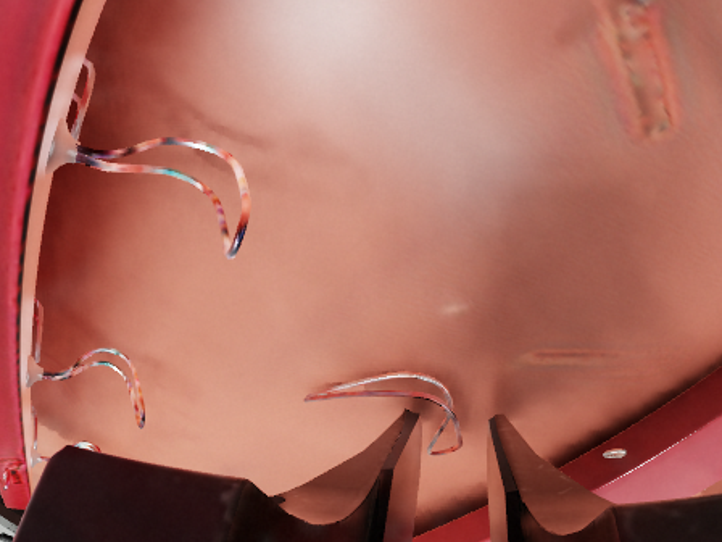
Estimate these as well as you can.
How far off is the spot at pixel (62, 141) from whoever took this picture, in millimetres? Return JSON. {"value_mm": 76}
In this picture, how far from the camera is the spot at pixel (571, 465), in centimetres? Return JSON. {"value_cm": 14.4}
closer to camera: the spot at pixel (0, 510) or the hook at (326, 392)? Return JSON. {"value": "hook at (326, 392)"}
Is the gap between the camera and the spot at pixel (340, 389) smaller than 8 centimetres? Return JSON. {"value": false}
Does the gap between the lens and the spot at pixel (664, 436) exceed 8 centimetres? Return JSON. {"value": true}
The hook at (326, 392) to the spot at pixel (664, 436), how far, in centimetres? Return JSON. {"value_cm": 10.0}
